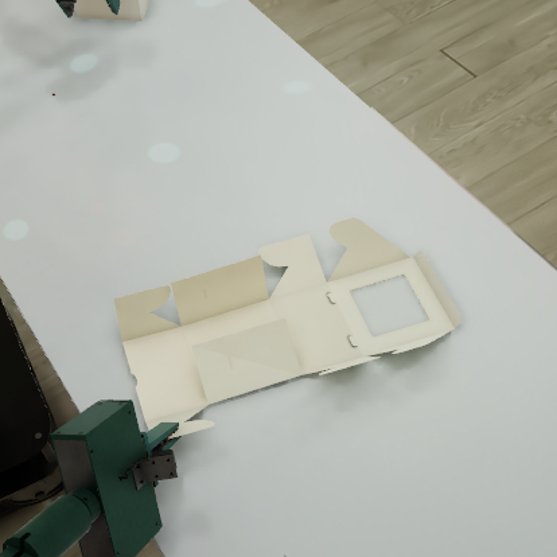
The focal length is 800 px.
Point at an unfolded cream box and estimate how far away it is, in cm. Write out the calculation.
Pixel: (229, 349)
Endpoints: (131, 373), (433, 268)
Size in pixels = √((433 - 131)² + (373 - 268)²) = 320 px
True size ≈ 41.5 cm
Depth = focal length · true size / size in pixels = 800 · 41.5 / 320 = 103.8 cm
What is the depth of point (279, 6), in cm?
266.5
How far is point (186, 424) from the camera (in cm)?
93.6
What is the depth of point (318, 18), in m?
2.607
